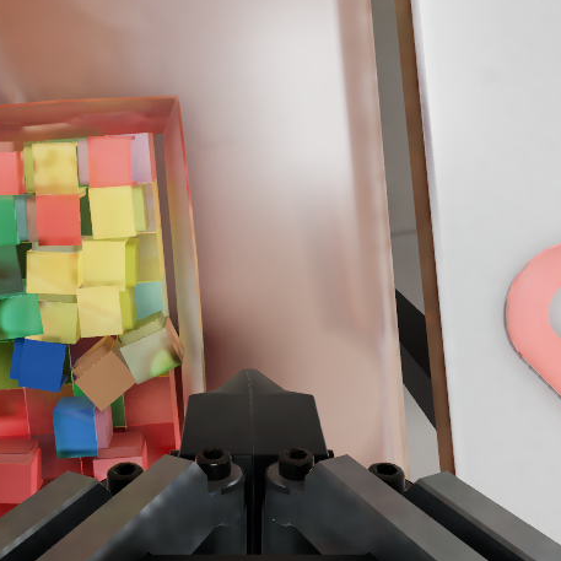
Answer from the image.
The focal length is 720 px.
Work out how much the end effector should move sideways and vertically to point at the yellow block seen at column 117, row 266.
a. 3.8 centimetres to the right and 1.8 centimetres up
b. 3.8 centimetres to the left and 1.8 centimetres up

b.

Determine if the end effector, advanced 5 centimetres along its pointing direction, would still be short of the yellow block seen at column 117, row 266.
a. Yes
b. No

b.

